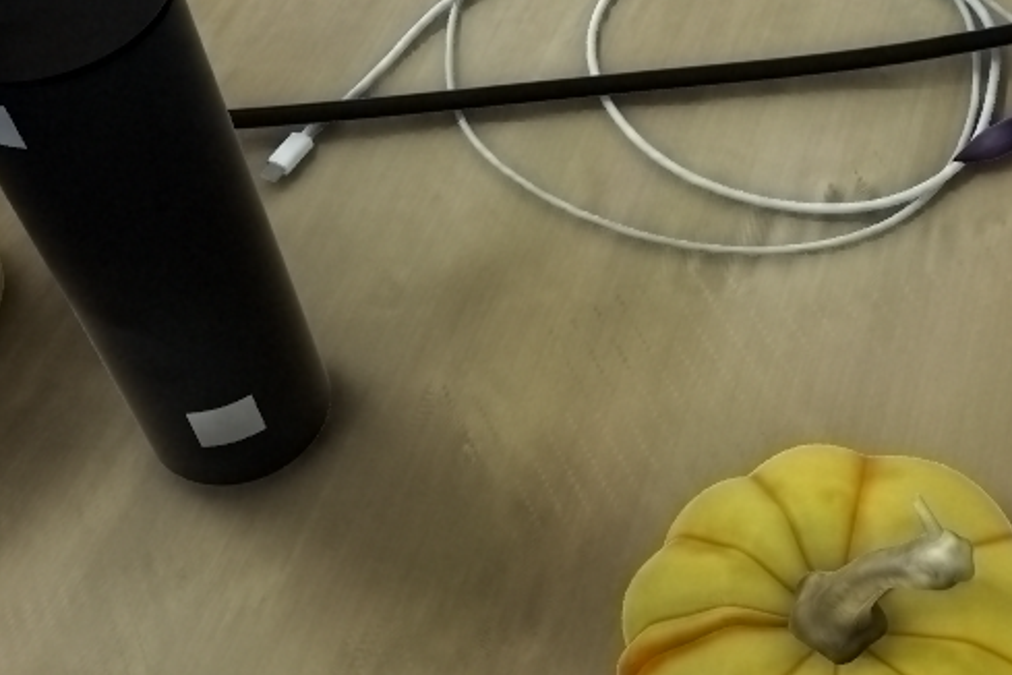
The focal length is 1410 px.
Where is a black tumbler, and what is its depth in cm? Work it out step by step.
Location: (108, 183)
Endpoints: (56, 281), (262, 203)
Apparent size = sqrt((262 - 56)^2 + (281 - 203)^2) = 220 px
Physical size: about 6.1 cm
Distance from the camera = focal length * physical size / apparent size = 1410 * 6.1 / 220 = 39.1 cm
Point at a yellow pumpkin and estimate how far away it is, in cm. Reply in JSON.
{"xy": [895, 657], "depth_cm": 35.8}
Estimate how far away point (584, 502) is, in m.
0.466
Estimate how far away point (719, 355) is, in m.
0.498
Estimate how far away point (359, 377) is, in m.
0.501
